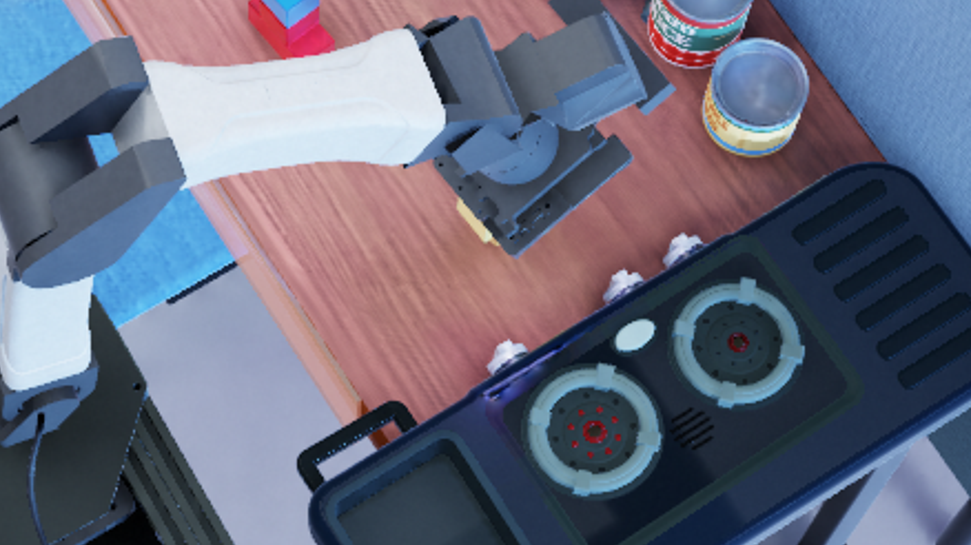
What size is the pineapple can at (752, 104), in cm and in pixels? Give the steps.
Real span ≈ 8.4 cm
Endpoints: (737, 156), (772, 40)
Span in pixels = √((772 − 737)² + (156 − 40)²) = 121 px
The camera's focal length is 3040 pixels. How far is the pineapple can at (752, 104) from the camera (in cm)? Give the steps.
Depth = focal length × real span ÷ span in pixels = 3040 × 8.4 ÷ 121 = 211.0 cm
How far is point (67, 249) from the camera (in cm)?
165.2
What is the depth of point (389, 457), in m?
1.966
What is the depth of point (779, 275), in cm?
200.5
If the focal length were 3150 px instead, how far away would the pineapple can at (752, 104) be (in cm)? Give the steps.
Depth = focal length × real span ÷ span in pixels = 3150 × 8.4 ÷ 121 = 218.7 cm
